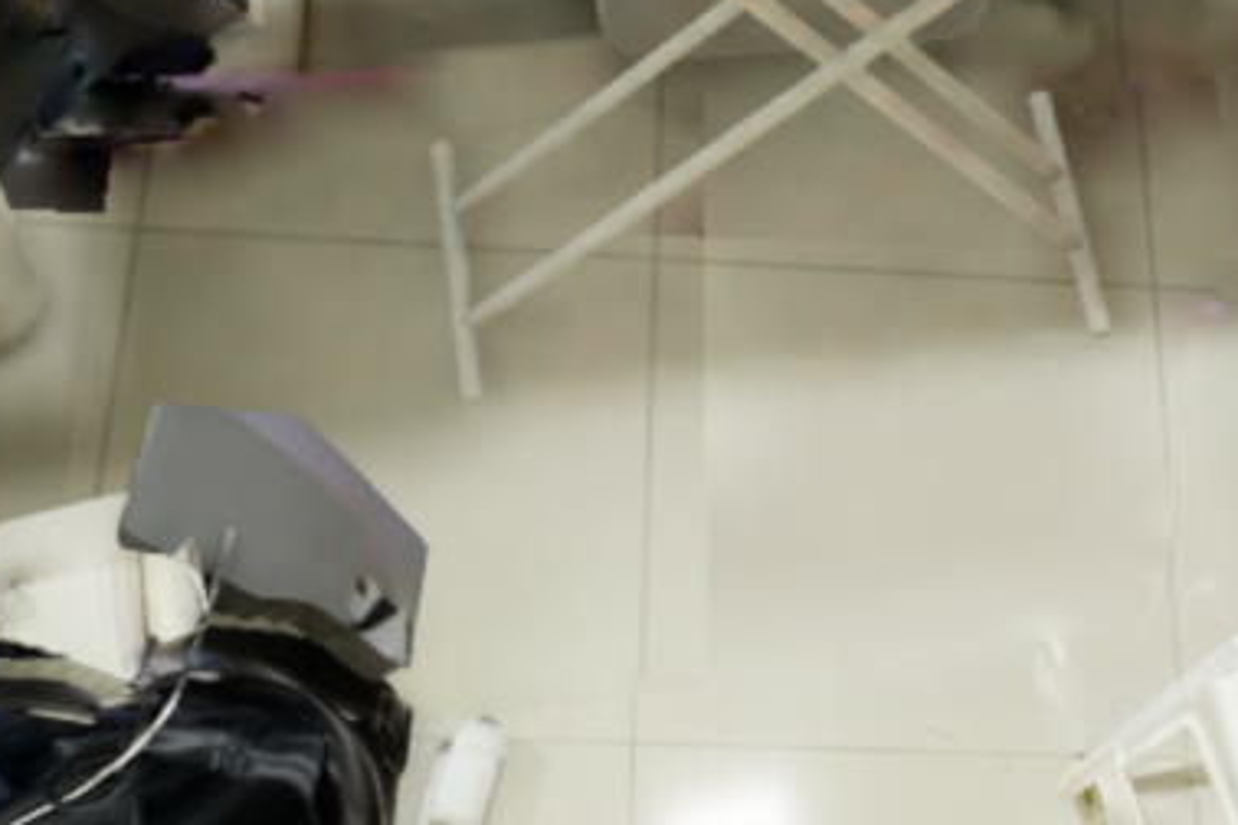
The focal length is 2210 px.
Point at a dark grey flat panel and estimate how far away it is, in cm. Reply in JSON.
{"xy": [270, 463], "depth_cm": 213.7}
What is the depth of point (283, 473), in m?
2.143
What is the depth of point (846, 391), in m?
2.557
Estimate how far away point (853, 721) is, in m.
2.381
